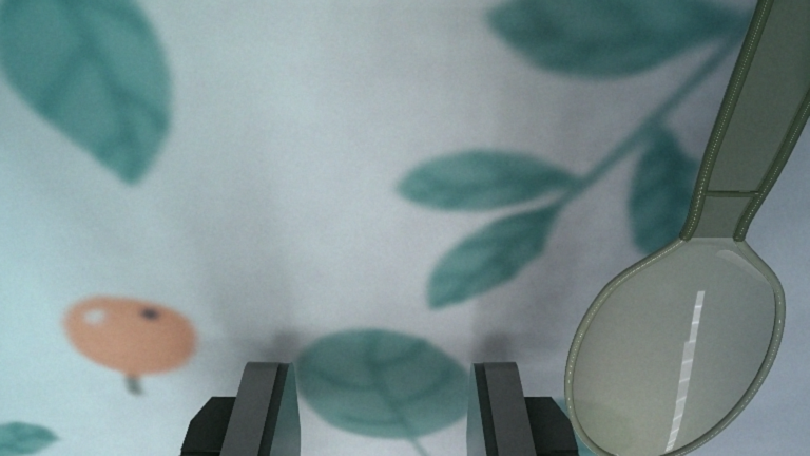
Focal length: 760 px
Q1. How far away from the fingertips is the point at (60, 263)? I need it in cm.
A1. About 5.5 cm

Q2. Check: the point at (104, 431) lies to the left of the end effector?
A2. Yep

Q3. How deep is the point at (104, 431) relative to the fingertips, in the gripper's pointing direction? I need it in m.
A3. About 0.019 m

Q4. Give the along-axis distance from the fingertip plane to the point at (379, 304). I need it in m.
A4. About 0.012 m

